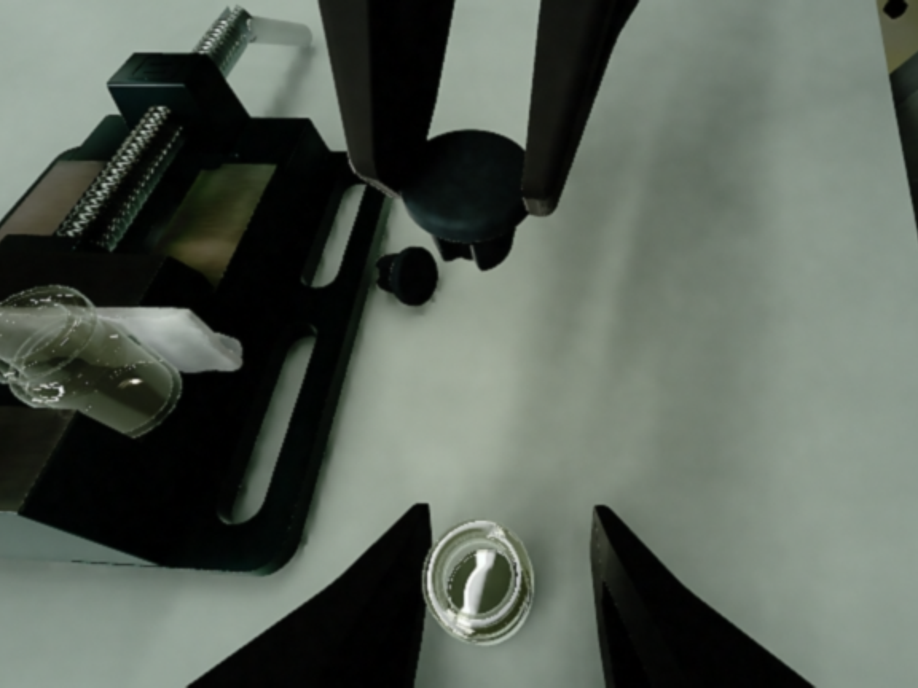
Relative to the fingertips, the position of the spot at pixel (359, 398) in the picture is higher.
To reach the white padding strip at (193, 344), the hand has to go left.
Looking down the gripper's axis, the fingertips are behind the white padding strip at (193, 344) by 1.6 centimeters.
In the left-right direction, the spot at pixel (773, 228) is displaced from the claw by 9.3 centimeters to the right.
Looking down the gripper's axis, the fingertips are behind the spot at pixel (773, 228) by 9.8 centimeters.
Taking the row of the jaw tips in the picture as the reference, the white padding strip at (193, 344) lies above it.
